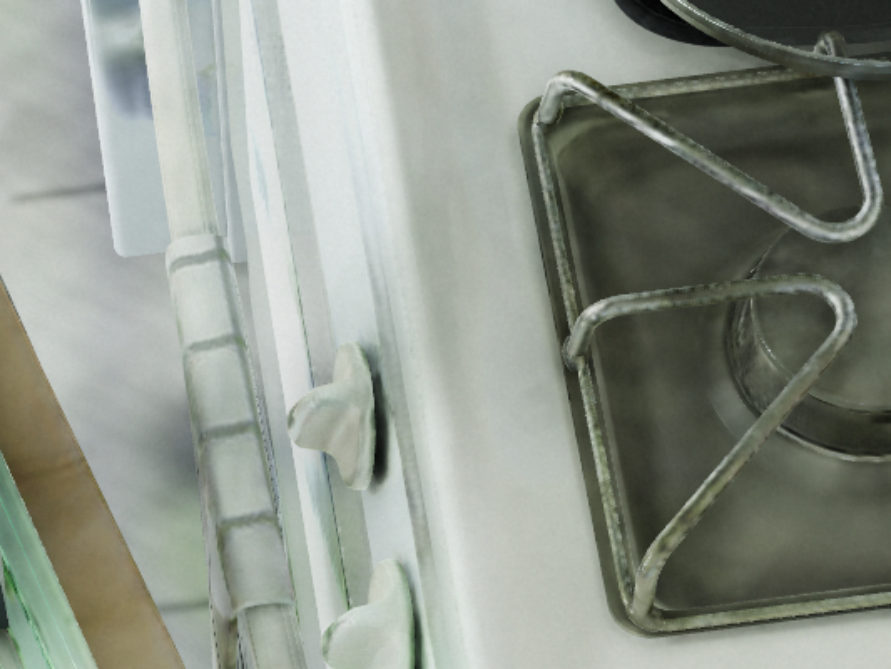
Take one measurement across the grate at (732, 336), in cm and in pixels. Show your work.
Physical size ≈ 10.2 cm
Edge pixels: (563, 357), (855, 321)
Apparent size = sqrt((855 - 563)^2 + (357 - 321)^2) = 294 px
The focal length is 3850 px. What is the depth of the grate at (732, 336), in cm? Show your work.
Depth = focal length * physical size / apparent size = 3850 * 10.2 / 294 = 133.6 cm
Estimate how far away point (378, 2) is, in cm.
139.8
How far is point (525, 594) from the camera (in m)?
1.291
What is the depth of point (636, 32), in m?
1.404
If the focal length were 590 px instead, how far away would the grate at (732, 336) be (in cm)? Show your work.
Depth = focal length * physical size / apparent size = 590 * 10.2 / 294 = 20.5 cm
